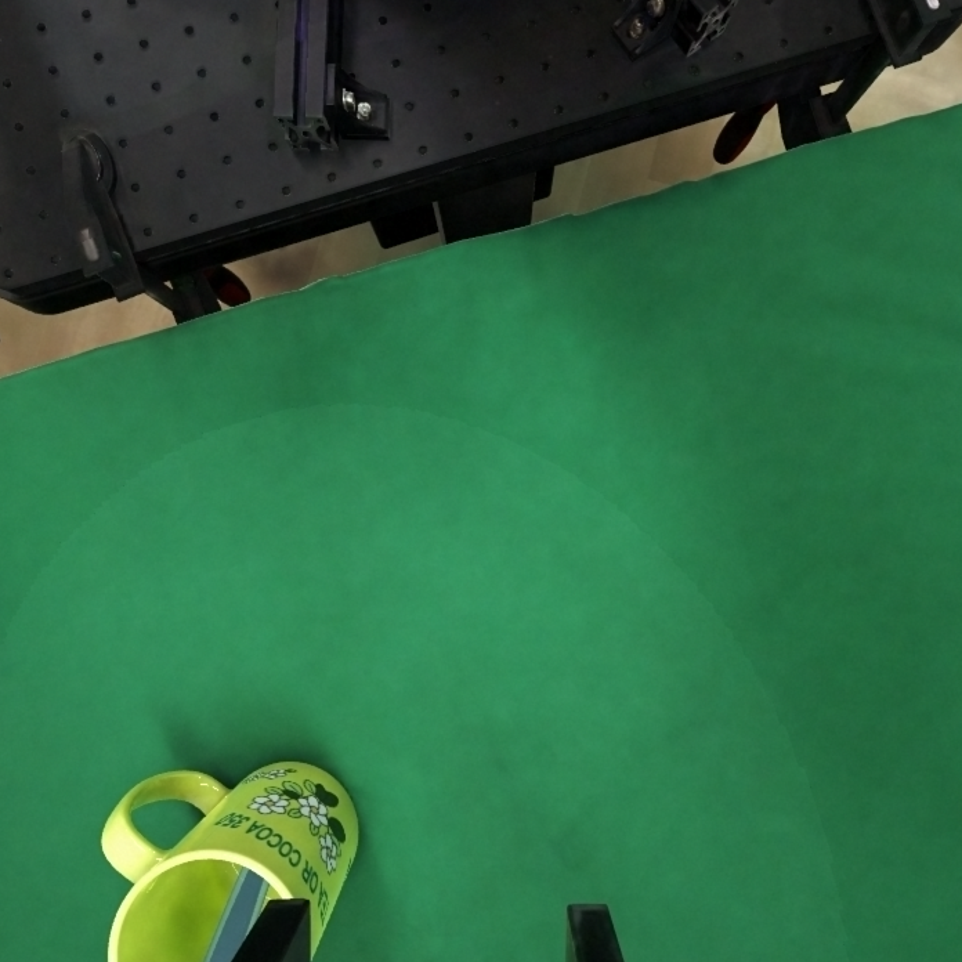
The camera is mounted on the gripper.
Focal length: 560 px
lateral correction for the spot at (270, 459) ... Left.
alignment offset from the tool axis to the spot at (384, 606) ... 5.8 cm to the left, then 1.7 cm up.
end effector to the spot at (384, 606) axial ... 24.2 cm.
camera depth of the spot at (700, 288) ... 34.8 cm.
lateral gap from the fingertips to the spot at (700, 288) ... 13.7 cm to the right.
fingertip advance needed to reach the spot at (270, 459) ... 24.7 cm.
